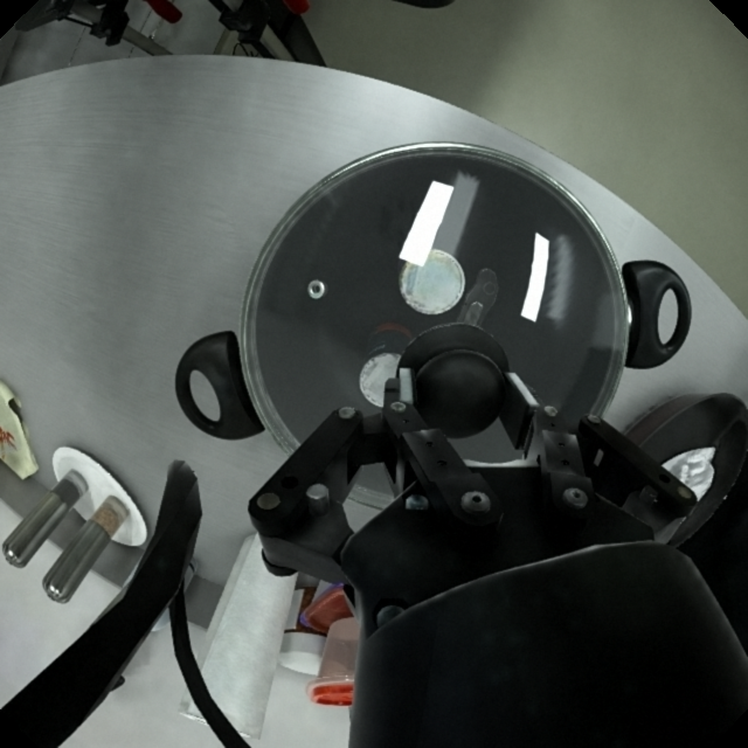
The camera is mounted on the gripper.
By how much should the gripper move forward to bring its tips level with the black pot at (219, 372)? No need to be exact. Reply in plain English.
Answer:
Roughly 0.04 meters.
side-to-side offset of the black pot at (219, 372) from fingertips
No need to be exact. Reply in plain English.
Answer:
For the black pot at (219, 372): 0.15 meters to the left.
